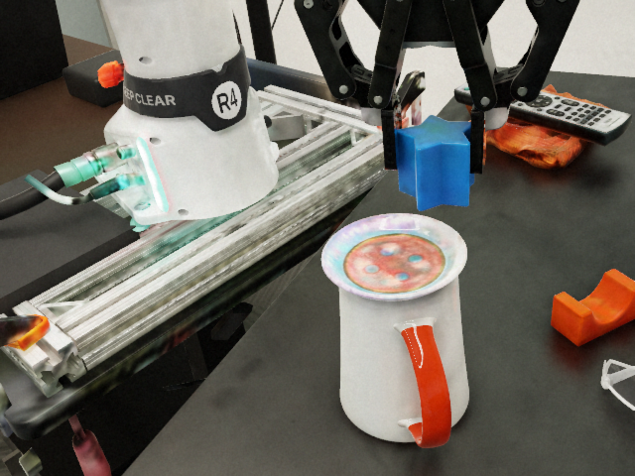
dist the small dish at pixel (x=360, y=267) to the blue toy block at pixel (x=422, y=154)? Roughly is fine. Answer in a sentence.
The distance separating the small dish at pixel (x=360, y=267) and the blue toy block at pixel (x=422, y=154) is roughly 4in.

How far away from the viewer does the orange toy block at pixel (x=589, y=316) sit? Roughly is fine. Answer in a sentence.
The camera's distance to the orange toy block at pixel (x=589, y=316) comes out to 19in.

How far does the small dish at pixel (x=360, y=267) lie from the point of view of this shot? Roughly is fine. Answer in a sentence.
Relative to the camera, the small dish at pixel (x=360, y=267) sits at a depth of 17in.

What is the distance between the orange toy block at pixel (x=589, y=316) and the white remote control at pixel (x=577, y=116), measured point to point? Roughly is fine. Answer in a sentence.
distance from the orange toy block at pixel (x=589, y=316) to the white remote control at pixel (x=577, y=116) is roughly 12in

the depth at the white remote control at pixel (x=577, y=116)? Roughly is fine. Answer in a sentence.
The white remote control at pixel (x=577, y=116) is at a depth of 29in.

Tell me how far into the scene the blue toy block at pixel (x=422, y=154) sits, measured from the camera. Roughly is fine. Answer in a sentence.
The camera is separated from the blue toy block at pixel (x=422, y=154) by 14in.

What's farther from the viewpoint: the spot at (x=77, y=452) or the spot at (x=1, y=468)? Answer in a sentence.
Of the pair the spot at (x=77, y=452) and the spot at (x=1, y=468), the one farther out is the spot at (x=1, y=468).

